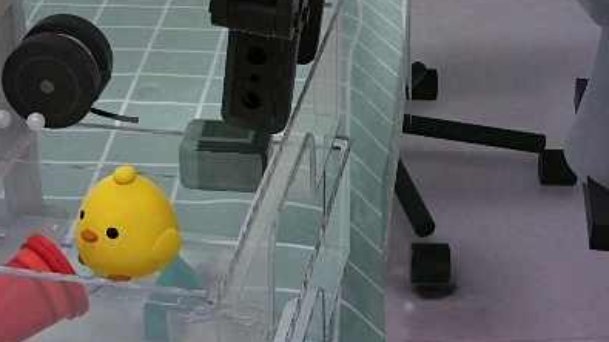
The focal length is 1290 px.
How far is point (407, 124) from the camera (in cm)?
210.0
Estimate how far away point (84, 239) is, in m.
0.406
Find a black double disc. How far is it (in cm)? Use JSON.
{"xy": [39, 67], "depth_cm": 49.7}
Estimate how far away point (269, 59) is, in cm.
40.2
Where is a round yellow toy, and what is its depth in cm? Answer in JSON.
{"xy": [110, 217], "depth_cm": 40.5}
